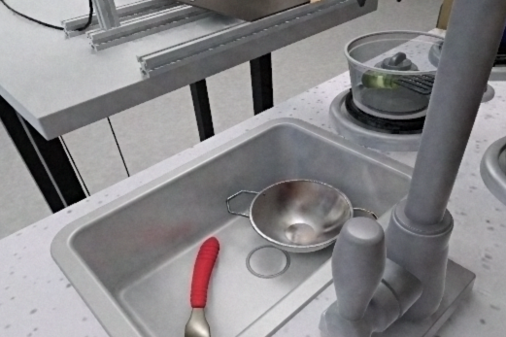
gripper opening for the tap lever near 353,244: 21mm.
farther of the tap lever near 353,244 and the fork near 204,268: The fork.
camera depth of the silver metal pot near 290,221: 398mm.
